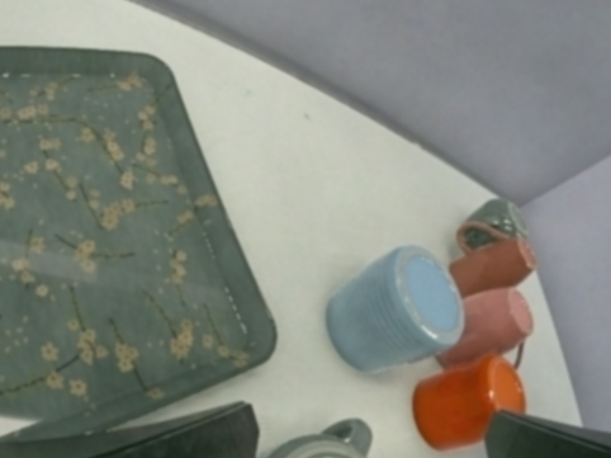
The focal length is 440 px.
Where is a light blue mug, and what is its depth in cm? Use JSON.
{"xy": [410, 305], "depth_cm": 33.9}
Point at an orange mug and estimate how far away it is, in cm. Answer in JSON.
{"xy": [478, 385], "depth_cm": 38.1}
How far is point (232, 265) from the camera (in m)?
0.33
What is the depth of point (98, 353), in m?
0.24
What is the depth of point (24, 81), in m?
0.26
